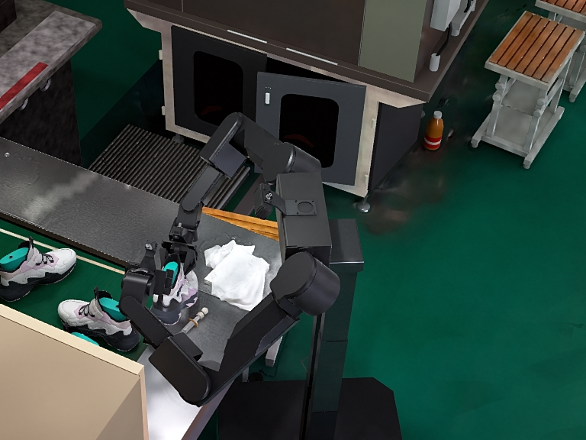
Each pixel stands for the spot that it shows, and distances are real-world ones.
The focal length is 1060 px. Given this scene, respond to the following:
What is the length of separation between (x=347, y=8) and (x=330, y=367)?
5.097ft

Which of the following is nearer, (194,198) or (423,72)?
(194,198)

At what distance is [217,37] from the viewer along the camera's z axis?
4.288 metres

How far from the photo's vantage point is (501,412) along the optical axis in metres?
3.894

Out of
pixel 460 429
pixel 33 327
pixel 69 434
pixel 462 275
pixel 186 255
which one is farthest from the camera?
pixel 462 275

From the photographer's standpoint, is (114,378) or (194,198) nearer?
(114,378)

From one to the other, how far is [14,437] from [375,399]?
1613mm

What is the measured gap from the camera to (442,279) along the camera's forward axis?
434.2 cm

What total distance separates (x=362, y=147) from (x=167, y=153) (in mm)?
925

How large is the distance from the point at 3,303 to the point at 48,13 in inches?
54.43

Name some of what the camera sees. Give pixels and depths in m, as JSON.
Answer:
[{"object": "white shoe", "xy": [27, 266], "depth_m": 3.109}, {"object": "white paper towels", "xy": [246, 278], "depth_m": 3.195}, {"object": "crumpled white rag", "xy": [216, 256], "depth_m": 3.247}]

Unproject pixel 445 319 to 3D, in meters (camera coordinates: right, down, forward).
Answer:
(0.605, 0.395, 4.190)

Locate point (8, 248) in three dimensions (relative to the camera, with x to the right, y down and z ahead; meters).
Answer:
(-0.893, 0.090, 3.307)

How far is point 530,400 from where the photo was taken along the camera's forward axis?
12.920 ft

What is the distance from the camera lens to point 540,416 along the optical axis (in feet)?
12.761

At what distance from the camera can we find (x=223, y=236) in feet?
10.998

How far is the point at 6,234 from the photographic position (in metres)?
3.348

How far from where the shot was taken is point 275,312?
2497 mm
